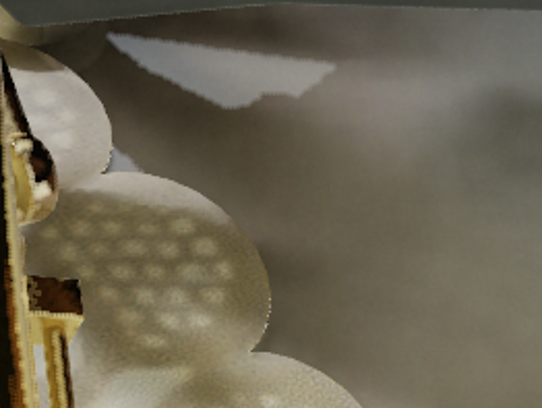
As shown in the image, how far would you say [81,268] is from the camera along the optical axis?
0.325m

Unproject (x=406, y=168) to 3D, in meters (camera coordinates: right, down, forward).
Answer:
(0.018, -0.005, 0.341)

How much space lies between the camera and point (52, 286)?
270 millimetres

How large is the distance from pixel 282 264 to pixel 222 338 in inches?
0.61

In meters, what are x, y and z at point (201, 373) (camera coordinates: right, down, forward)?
(-0.008, 0.020, 0.315)

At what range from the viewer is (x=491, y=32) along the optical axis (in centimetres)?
35.9

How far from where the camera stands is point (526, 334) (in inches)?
12.74

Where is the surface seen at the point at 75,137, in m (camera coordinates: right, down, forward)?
(-0.026, -0.009, 0.340)

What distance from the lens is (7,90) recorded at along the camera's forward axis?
283mm

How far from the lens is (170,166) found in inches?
13.37

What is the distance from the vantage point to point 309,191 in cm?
33.8

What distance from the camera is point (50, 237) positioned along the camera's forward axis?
328mm

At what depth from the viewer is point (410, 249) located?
0.332 m
